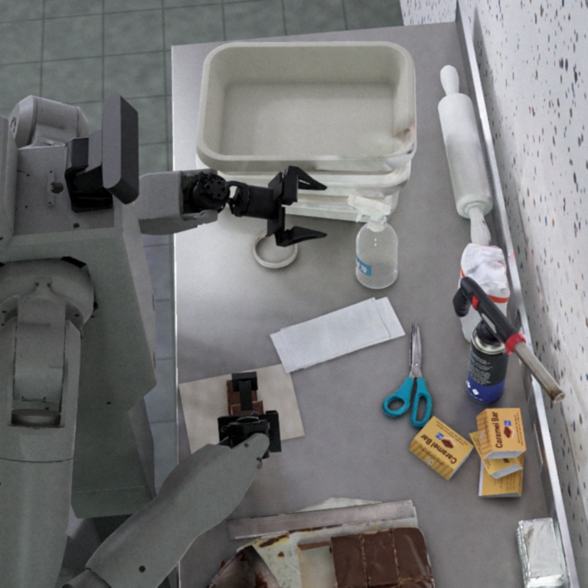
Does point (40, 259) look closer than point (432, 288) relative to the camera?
Yes

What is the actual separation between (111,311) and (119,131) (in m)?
0.31

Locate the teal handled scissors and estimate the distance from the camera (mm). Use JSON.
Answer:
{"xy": [404, 392], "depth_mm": 2549}

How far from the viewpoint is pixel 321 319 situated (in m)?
2.66

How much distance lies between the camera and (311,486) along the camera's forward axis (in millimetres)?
2458

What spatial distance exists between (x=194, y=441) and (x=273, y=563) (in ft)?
0.92

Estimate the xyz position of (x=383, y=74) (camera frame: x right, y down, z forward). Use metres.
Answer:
(0.177, -0.436, 2.792)

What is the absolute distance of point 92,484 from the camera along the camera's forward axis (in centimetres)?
259.6

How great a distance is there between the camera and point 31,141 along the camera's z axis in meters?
2.22

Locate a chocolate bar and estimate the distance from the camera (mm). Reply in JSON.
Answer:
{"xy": [377, 576], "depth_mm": 2327}

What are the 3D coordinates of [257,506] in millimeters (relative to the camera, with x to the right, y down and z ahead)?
(-63, 369, 2440)

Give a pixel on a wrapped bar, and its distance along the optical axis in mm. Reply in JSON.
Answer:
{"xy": [540, 563], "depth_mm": 2278}

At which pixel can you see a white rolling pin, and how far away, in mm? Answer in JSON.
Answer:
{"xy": [476, 187], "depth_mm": 2743}

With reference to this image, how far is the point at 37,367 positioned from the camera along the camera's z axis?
1.97m

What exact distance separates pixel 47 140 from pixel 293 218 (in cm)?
73.0

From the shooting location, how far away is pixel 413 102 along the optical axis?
2.66 meters

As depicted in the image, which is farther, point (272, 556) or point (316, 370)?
point (316, 370)

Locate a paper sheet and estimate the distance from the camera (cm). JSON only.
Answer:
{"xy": [394, 329], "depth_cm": 263.9}

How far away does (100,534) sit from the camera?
9.295 ft

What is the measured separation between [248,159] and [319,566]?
0.75 meters

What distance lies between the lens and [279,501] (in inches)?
96.21

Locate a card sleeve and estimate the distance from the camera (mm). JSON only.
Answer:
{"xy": [495, 441], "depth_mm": 2397}

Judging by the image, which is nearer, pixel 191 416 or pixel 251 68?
pixel 191 416
